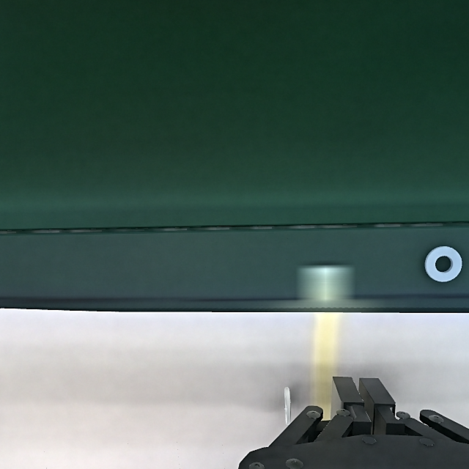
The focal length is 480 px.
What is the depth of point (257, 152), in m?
0.196
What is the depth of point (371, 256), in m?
0.192
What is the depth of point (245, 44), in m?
0.191
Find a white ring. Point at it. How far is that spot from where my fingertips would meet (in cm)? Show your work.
Where the fingertips would meet: pixel (352, 396), depth ≈ 18.7 cm
White ring: pixel (429, 259), depth ≈ 18.9 cm
Forward = object depth − fingertip depth = 18.9 − 18.7 = 0.2 cm
Right of the fingertips ≈ 3.1 cm
Down from the fingertips ≈ -5.3 cm
Total distance = √(forward² + right² + down²) = √(0.2² + 3.1² + (-5.3)²) = 6.1 cm
